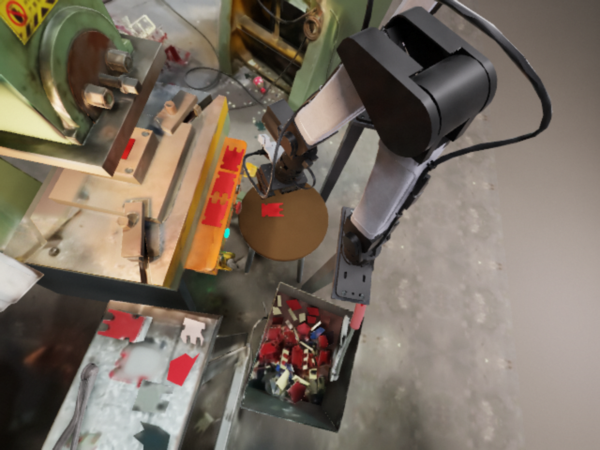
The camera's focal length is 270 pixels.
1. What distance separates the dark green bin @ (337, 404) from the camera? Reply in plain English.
Close to 0.699 m.
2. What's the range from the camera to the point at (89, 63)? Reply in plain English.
0.352 m from the camera.
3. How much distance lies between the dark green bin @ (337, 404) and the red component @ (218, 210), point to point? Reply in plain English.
About 0.593 m, straight-line.
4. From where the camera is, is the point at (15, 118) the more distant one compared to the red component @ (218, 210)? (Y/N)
N.
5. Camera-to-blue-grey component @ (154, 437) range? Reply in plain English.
It's about 0.525 m away.
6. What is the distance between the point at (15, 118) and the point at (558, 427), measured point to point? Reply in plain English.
Around 2.147 m.
